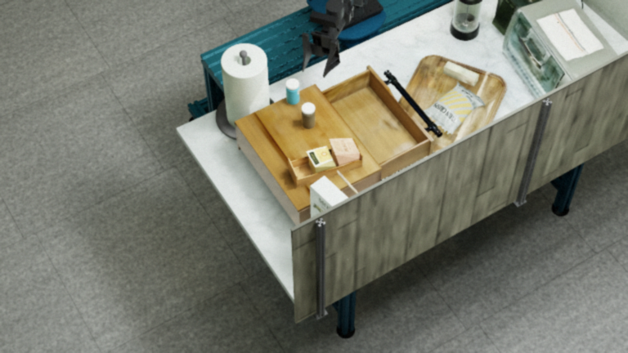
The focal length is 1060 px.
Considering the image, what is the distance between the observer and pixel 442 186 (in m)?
3.055

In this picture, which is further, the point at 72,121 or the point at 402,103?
the point at 72,121

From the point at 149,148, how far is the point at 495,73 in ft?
4.909

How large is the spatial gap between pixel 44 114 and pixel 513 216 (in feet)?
6.500

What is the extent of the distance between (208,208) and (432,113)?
1094 mm

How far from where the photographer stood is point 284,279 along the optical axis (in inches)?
125.83

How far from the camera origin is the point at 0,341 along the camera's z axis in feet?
12.656

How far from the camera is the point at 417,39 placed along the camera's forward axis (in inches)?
147.73

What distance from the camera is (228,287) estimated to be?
3.981 meters

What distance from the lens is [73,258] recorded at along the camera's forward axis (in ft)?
13.308

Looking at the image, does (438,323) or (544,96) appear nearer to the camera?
(544,96)

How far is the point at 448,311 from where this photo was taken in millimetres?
3916

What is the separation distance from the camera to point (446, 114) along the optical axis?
351.6 centimetres

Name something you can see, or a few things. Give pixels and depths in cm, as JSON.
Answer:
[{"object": "white striped towel", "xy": [570, 33], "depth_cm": 346.4}, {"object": "butter", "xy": [466, 74], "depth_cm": 359.5}, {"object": "wooden caddy", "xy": [296, 169], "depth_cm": 325.4}, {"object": "pink box", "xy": [342, 154], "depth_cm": 319.5}]

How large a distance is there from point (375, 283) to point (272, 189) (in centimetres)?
83.0

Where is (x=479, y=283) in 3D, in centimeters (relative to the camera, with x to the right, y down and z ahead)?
(62.0, 40.3, 398.3)

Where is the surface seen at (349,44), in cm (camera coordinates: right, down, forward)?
(12.8, -47.6, 383.0)

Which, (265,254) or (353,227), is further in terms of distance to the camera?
(265,254)
